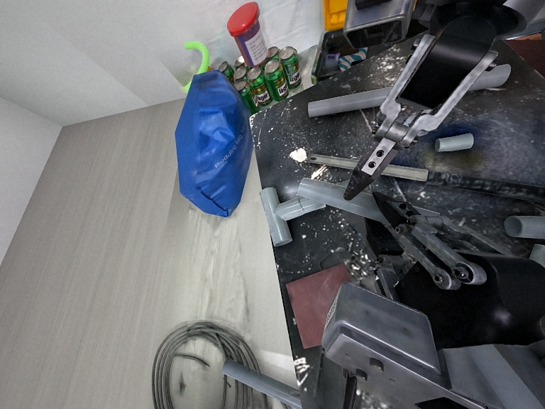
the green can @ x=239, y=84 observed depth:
60.7 cm
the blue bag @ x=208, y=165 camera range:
49.3 cm
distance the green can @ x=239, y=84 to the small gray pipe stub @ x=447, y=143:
61.6 cm
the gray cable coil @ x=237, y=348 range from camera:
49.4 cm
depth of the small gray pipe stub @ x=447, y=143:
25.2 cm
